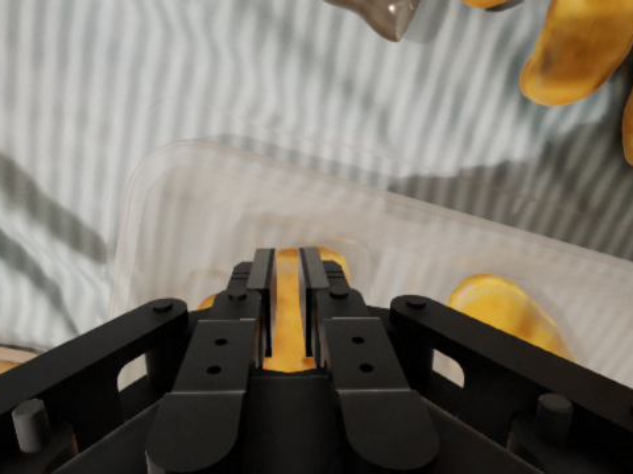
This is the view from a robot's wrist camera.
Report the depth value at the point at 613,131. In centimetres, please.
about 24.0 centimetres

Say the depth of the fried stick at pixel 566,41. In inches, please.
about 7.8 inches

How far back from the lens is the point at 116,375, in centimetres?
about 9.1 centimetres

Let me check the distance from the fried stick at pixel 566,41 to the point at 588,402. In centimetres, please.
about 17.5 centimetres

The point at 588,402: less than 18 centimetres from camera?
yes

